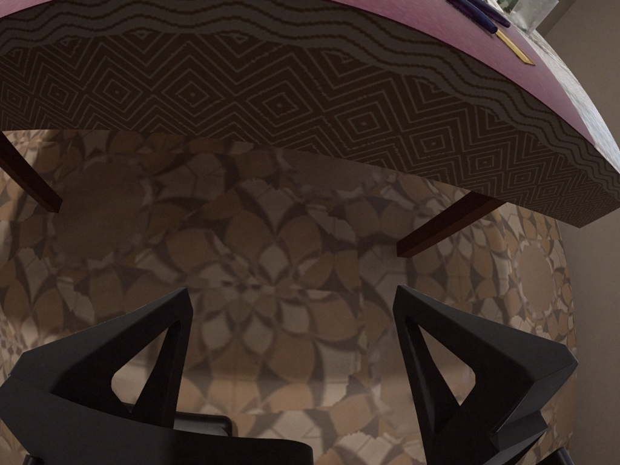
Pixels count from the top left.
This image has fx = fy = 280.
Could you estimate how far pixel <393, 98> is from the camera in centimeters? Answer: 21.6 cm
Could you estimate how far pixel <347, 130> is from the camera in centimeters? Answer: 25.9 cm
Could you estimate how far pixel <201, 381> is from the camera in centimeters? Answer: 70.0 cm
